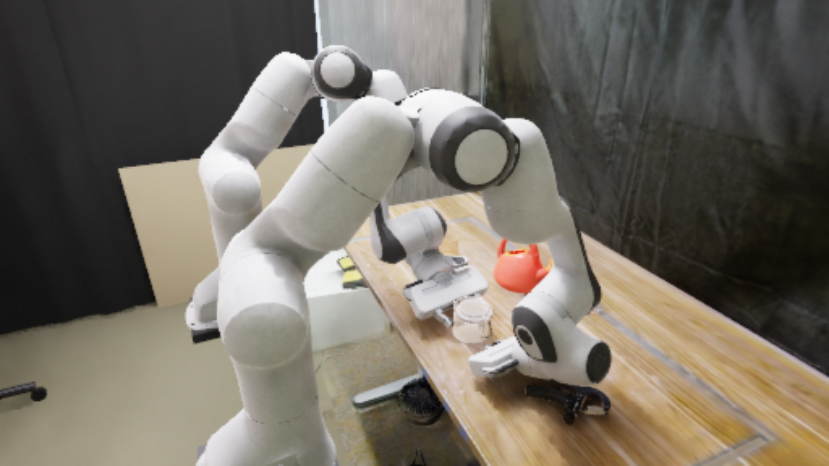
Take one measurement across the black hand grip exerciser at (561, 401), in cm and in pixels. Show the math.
Actual size ≈ 15.2 cm
Opposite edges: (524, 394), (608, 412)
Size in pixels = √((608 - 524)² + (412 - 394)²) = 86 px
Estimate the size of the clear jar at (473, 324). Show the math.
Actual size ≈ 10.6 cm
Opposite edges: (473, 296), (473, 344)
Size in pixels = 344 - 296 = 48 px
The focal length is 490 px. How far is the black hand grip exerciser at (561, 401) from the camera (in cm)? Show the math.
Depth = focal length · actual size / size in pixels = 490 · 15.2 / 86 = 86.6 cm
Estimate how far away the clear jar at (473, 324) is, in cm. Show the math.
Depth = focal length · actual size / size in pixels = 490 · 10.6 / 48 = 108.2 cm
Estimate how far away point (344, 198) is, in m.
0.588
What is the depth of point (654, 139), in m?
1.290
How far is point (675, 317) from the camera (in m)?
1.175
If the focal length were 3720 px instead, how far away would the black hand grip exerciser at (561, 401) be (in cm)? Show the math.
Depth = focal length · actual size / size in pixels = 3720 · 15.2 / 86 = 657.5 cm
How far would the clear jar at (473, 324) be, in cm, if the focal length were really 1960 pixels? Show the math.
Depth = focal length · actual size / size in pixels = 1960 · 10.6 / 48 = 432.8 cm
